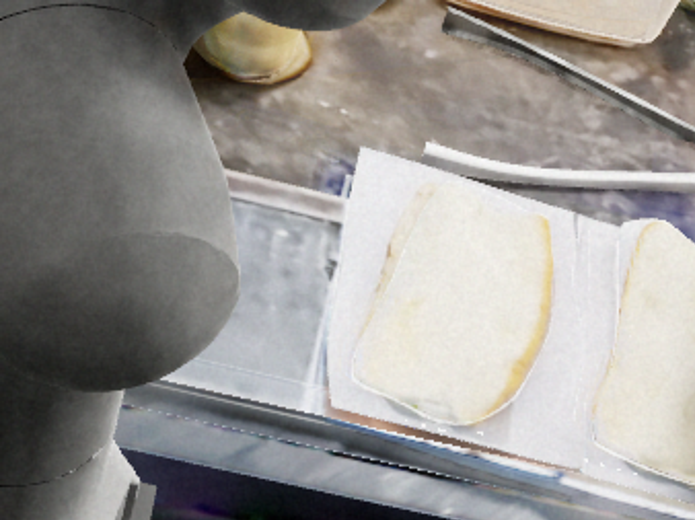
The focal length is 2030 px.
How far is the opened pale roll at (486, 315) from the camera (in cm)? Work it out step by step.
Actual size ≈ 10.3 cm
Endpoints: (394, 272), (544, 343)
Size in pixels = √((544 − 394)² + (343 − 272)²) = 166 px
Distance from the camera = focal length × actual size / size in pixels = 2030 × 10.3 / 166 = 126.0 cm
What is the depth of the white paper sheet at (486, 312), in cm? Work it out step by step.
Actual size ≈ 16.0 cm
Endpoints: (337, 275), (583, 336)
Size in pixels = √((583 − 337)² + (336 − 275)²) = 253 px
Distance from the camera = focal length × actual size / size in pixels = 2030 × 16.0 / 253 = 128.4 cm
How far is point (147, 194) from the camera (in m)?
0.735
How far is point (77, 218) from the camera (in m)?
0.725
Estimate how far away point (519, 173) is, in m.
1.366
